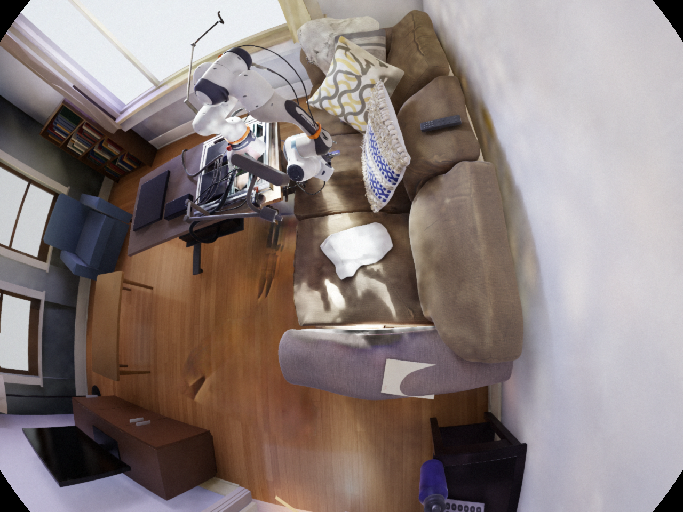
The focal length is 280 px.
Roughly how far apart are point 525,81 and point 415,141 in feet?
1.710

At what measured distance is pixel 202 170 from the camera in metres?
1.324

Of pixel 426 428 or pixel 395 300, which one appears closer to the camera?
pixel 395 300

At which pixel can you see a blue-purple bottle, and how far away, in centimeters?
(436, 486), 63.1 centimeters

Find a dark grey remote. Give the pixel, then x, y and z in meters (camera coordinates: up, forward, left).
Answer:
[441,121], at (0.537, 0.975, -0.398)

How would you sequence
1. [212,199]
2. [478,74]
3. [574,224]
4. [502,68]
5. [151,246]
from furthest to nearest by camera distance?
[151,246]
[212,199]
[478,74]
[502,68]
[574,224]

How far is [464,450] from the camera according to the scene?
0.889m

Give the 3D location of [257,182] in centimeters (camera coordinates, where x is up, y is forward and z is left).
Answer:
(34.2, 122.4, 39.1)

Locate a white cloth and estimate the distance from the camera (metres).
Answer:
(362, 251), 1.292 metres

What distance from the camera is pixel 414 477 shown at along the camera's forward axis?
1306 millimetres

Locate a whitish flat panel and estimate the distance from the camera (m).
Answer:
(397, 371), 0.909 m

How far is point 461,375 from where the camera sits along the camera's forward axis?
0.835 metres

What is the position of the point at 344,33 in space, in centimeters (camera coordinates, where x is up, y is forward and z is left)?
(142.2, 137.7, -2.2)

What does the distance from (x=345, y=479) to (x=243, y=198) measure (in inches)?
71.02

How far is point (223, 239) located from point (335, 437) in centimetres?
170.6

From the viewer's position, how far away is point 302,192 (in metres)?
1.467

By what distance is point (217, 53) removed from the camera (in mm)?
1715

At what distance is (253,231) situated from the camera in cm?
207.6

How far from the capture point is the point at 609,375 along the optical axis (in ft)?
1.237

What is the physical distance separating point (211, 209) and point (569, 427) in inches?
66.35

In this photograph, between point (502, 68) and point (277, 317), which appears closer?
point (502, 68)

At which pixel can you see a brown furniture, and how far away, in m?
(462, 221), 0.847 m
